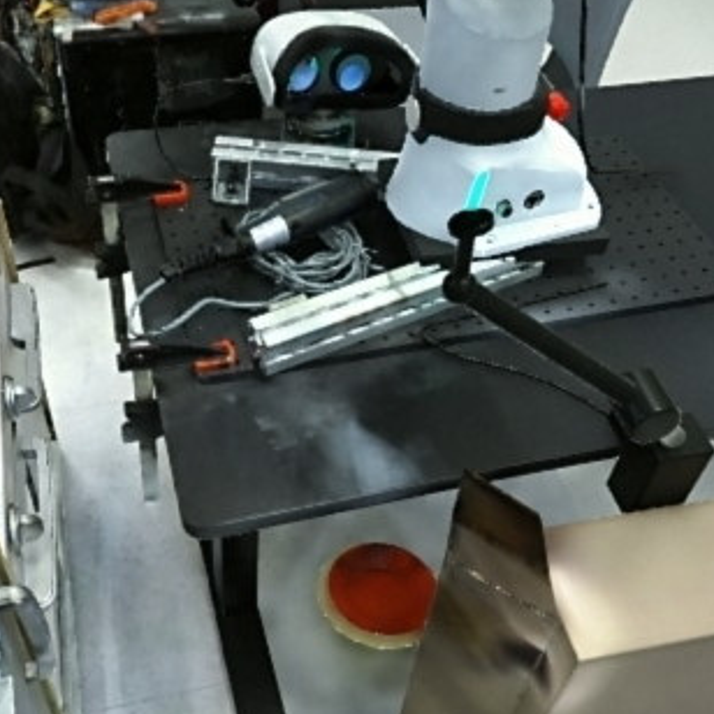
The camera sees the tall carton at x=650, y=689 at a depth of 0.81 meters.
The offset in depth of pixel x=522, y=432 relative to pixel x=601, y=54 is -0.75 meters.
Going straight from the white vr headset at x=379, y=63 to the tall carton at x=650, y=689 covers 0.76 meters.
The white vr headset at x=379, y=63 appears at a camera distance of 1.12 meters.
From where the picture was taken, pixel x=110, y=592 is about 1.47 meters away.
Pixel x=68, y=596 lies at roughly 1.42 meters from the camera.
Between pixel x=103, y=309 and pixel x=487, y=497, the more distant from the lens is pixel x=103, y=309.
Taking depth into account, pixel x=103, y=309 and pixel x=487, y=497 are 1.39 meters apart.
